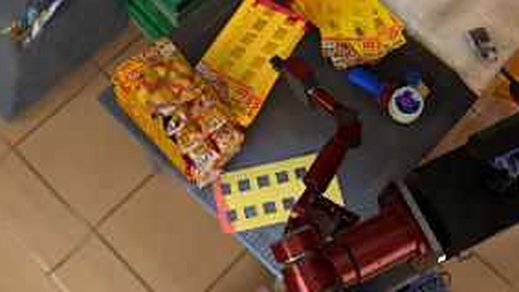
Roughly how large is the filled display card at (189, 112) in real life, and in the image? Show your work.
True size ≈ 36.1 cm
Edge pixels: (143, 50), (221, 155)
Size in pixels = sqrt((221 - 143)^2 + (155 - 50)^2) = 131 px
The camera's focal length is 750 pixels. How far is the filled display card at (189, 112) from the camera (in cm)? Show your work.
Distance from the camera = focal length * true size / size in pixels = 750 * 36.1 / 131 = 206.7 cm
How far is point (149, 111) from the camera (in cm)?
194.0
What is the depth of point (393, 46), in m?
2.239
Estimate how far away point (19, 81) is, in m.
2.726
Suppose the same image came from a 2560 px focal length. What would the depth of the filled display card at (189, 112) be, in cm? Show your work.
Distance from the camera = focal length * true size / size in pixels = 2560 * 36.1 / 131 = 705.5 cm
